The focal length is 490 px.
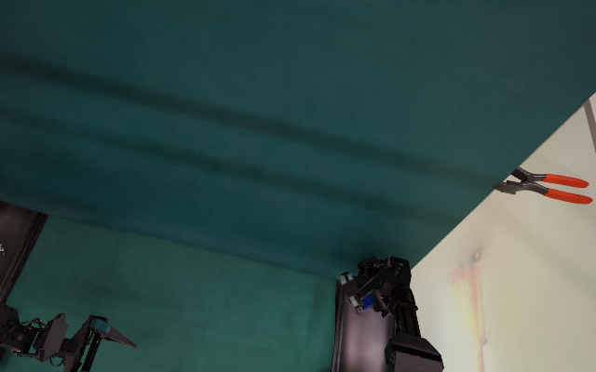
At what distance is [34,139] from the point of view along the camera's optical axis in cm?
113.0

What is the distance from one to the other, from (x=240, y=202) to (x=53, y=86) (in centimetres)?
48.6

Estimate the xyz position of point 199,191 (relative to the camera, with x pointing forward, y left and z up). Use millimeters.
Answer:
(1208, 241, -13)

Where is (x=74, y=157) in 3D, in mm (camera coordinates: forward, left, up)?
(1167, 530, 67)

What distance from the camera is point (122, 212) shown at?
133.9 centimetres

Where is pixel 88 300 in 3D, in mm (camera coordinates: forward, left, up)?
(1266, 539, -296)

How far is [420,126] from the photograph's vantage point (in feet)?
2.951

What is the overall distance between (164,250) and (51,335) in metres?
0.479

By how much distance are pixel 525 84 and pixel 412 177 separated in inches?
12.25

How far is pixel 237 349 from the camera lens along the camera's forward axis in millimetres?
1279

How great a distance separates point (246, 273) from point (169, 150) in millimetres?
472

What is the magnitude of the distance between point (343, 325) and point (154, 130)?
2.445ft

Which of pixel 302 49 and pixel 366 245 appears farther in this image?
pixel 366 245

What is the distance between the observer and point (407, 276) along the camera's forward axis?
3.589 ft

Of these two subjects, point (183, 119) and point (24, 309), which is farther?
point (24, 309)

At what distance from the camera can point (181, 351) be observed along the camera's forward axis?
1248mm

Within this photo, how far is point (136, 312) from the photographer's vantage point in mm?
1276

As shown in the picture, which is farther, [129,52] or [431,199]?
[431,199]

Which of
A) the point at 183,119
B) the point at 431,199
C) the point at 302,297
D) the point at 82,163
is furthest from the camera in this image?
the point at 302,297

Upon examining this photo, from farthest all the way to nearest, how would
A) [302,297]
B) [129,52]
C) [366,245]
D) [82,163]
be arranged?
[302,297] > [366,245] > [82,163] > [129,52]

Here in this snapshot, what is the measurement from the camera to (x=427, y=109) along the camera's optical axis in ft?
2.821

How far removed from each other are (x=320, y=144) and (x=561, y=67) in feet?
1.442

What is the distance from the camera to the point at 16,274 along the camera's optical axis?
4.137 feet
